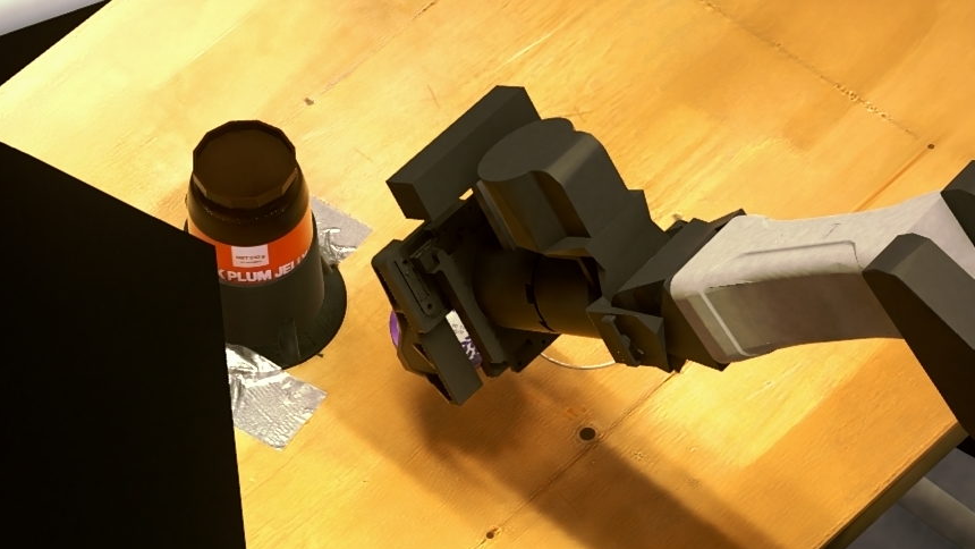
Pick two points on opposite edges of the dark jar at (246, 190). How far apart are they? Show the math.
True span ~ 9.5 cm
Edges: (239, 120), (256, 283)
Apparent span = sqrt((256 - 239)**2 + (283 - 120)**2) = 164 px
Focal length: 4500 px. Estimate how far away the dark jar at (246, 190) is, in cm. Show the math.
Depth = focal length * true span / apparent span = 4500 * 9.5 / 164 = 260.7 cm
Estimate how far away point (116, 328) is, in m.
1.194
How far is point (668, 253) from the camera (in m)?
2.360
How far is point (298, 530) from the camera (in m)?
2.579
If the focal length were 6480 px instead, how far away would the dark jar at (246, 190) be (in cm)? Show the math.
Depth = focal length * true span / apparent span = 6480 * 9.5 / 164 = 375.4 cm
